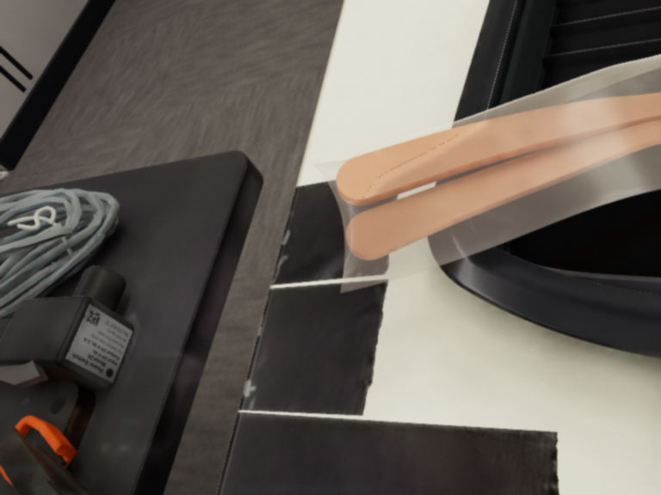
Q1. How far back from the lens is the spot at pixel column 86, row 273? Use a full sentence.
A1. The z-distance from the camera to the spot at pixel column 86, row 273 is 329mm.

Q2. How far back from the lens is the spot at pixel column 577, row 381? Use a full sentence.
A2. The z-distance from the camera to the spot at pixel column 577, row 381 is 167mm.

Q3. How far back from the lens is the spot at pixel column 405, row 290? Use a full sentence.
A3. The z-distance from the camera to the spot at pixel column 405, row 290 is 210mm.

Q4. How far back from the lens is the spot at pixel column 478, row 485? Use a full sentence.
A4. The z-distance from the camera to the spot at pixel column 478, row 485 is 164mm.

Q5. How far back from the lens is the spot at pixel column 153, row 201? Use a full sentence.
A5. The z-distance from the camera to the spot at pixel column 153, row 201 is 392mm.

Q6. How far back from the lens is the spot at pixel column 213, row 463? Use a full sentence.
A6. The z-distance from the camera to the spot at pixel column 213, row 463 is 1135mm.

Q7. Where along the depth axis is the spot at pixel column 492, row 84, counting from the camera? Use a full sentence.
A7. From the viewpoint of this photo, the spot at pixel column 492, row 84 is 200mm away.

